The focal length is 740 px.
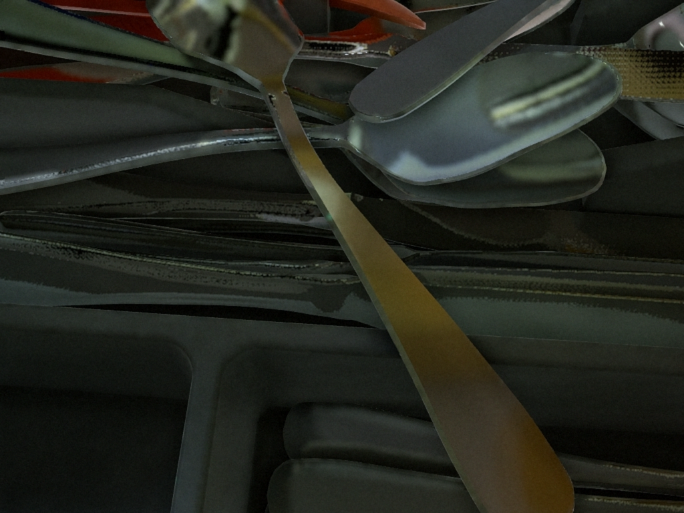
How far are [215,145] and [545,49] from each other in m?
0.100

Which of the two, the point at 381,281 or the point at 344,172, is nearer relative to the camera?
the point at 381,281

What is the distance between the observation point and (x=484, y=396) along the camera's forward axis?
0.503 feet

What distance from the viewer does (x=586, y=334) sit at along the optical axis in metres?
0.203

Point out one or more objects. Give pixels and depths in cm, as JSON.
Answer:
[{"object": "silver spoon", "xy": [260, 52], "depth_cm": 19.6}]

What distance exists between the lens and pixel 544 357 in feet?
0.540

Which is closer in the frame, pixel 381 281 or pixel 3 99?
pixel 381 281

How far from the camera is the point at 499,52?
0.715 ft

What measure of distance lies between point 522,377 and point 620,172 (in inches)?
2.93

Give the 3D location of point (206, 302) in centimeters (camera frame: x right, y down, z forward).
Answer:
(-3.7, 1.3, 20.3)

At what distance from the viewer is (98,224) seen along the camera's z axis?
0.203 m

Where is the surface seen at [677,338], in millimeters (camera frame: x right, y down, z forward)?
(91, 22, 202)

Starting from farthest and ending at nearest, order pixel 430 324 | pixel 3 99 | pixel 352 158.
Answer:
pixel 352 158 → pixel 3 99 → pixel 430 324

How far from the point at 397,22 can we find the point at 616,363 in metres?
0.138

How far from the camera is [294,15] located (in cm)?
24.5

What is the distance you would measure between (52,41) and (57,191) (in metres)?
0.045

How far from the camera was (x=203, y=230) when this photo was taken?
22.1 centimetres

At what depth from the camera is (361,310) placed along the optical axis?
0.203m
